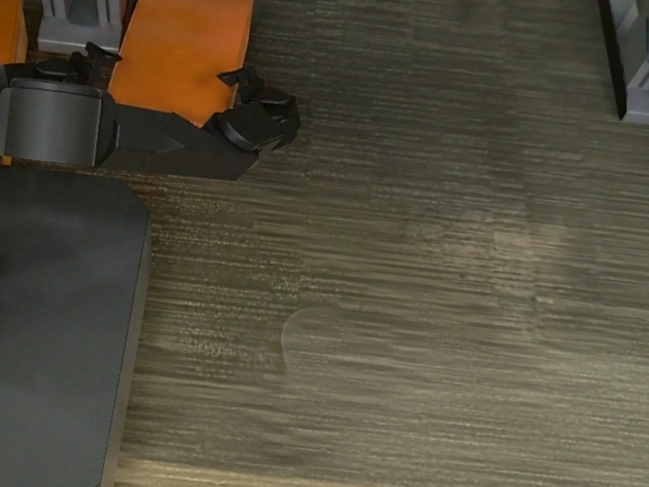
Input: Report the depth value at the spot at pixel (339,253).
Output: About 190 cm
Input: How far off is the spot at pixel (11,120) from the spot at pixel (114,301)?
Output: About 47 cm
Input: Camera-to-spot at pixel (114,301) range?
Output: About 149 cm
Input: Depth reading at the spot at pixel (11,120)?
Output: About 110 cm
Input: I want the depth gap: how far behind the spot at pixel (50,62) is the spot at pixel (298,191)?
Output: About 27 cm
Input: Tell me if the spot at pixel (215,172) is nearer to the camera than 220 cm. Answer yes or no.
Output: Yes
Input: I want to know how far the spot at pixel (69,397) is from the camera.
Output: About 140 cm
